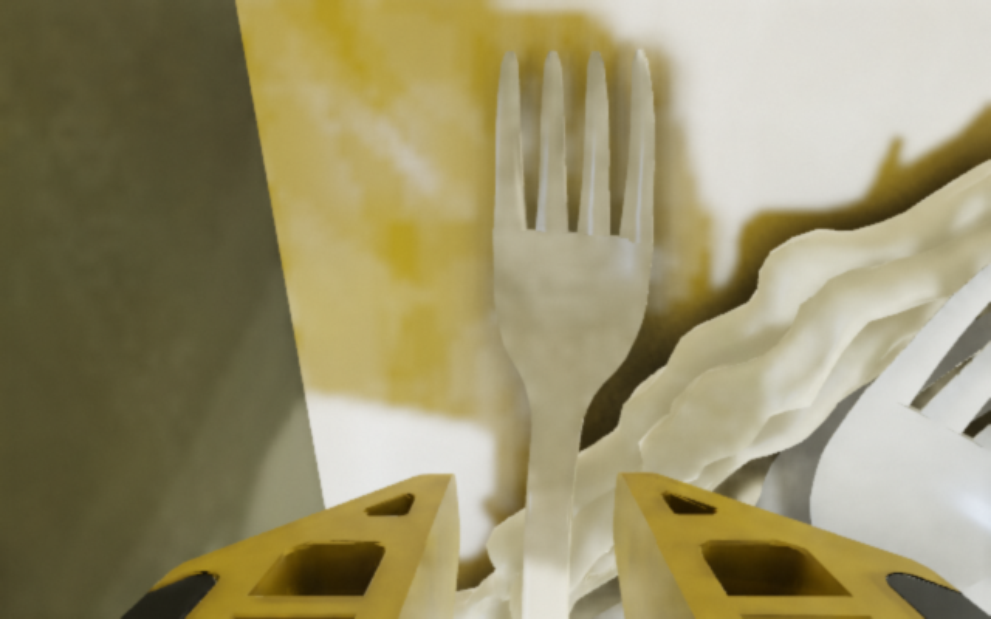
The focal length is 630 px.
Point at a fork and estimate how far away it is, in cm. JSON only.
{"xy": [586, 324], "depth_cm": 9.8}
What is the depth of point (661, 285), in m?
0.098
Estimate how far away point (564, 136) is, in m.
0.089
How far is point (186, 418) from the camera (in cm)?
9.6
